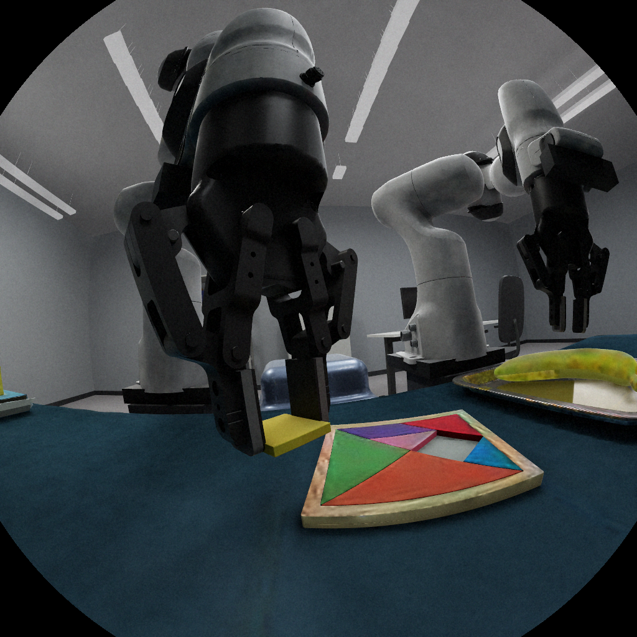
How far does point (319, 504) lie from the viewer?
3.89 inches

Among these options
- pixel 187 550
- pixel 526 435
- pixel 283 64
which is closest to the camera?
pixel 187 550

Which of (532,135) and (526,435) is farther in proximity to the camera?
(532,135)

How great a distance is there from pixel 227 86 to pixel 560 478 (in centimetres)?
26.1

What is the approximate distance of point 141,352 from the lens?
1.196 ft

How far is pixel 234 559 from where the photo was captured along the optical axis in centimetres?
6.8

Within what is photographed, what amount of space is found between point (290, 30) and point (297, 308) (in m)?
0.203

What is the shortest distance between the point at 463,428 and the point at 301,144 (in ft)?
0.659

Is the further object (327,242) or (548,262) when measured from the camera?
(548,262)

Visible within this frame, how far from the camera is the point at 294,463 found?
0.522ft

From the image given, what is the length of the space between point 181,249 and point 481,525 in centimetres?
48.0

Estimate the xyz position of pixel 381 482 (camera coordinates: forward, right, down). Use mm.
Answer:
(112, 32, 84)

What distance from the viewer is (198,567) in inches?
2.36

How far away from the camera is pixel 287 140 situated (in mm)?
95

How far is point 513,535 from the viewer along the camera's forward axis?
55 millimetres

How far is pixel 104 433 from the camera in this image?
18.9 centimetres

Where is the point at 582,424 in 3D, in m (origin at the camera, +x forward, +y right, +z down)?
(0.106, 0.191, 0.077)

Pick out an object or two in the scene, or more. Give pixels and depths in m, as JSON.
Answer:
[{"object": "purple parallelogram tile", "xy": [365, 432], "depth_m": 0.183}, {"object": "red triangle tile", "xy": [460, 425], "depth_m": 0.161}, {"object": "blue triangle tile", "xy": [483, 455], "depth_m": 0.112}, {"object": "tangram board", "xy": [351, 516], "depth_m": 0.088}, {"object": "yellow banana", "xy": [518, 367], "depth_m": 0.235}, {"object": "green triangle tile", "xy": [343, 476], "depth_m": 0.123}]
